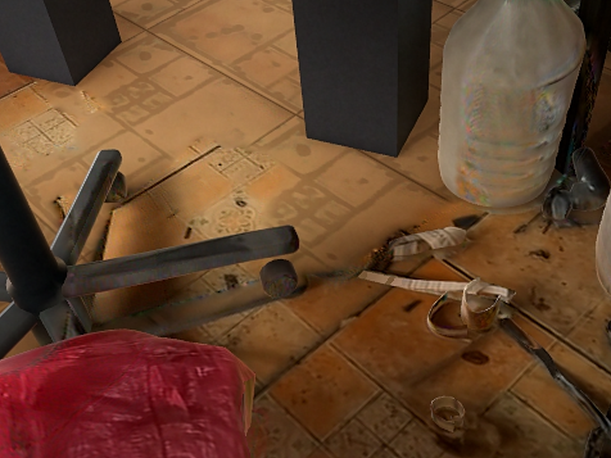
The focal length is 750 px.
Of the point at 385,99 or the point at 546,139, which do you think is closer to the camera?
the point at 546,139

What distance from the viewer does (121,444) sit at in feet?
1.86

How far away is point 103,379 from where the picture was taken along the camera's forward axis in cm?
61.4

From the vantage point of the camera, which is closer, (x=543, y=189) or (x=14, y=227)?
(x=14, y=227)

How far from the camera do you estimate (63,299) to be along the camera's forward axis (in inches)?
31.00

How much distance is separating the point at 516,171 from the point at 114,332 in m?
0.51

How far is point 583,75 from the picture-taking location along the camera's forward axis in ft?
2.95

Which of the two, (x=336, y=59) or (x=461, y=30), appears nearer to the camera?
(x=461, y=30)

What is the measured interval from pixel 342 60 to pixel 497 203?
0.27 meters

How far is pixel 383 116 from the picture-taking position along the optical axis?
40.17 inches

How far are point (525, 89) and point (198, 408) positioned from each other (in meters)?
0.49

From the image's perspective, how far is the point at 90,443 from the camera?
0.56 metres

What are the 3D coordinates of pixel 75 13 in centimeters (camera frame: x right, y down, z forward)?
(-36.7, -34.3, 121.2)

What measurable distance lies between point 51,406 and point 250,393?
220 millimetres

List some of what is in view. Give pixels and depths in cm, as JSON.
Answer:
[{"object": "large plastic bottle", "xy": [502, 104], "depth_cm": 83.7}, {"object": "grey swivel chair", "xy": [45, 279], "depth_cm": 76.5}, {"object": "curled strip", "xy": [469, 316], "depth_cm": 83.5}]

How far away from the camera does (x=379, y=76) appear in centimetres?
97.7

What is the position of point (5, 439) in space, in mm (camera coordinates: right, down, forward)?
(-212, 149, 529)

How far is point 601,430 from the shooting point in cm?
74.2
